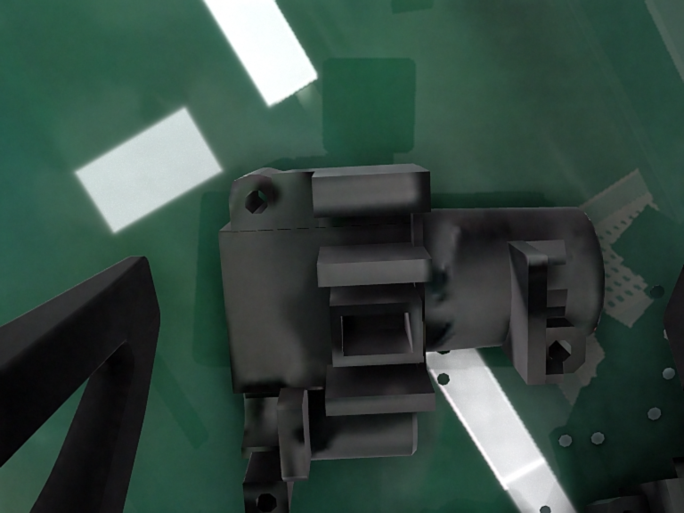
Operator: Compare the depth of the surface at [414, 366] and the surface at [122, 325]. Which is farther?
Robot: surface at [414, 366]
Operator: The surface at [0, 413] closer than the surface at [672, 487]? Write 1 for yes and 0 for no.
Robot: 1
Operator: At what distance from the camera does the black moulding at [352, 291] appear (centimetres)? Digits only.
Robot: 10.6
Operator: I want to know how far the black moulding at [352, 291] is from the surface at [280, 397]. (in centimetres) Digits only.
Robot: 2.3
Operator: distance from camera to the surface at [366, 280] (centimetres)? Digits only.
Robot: 9.6
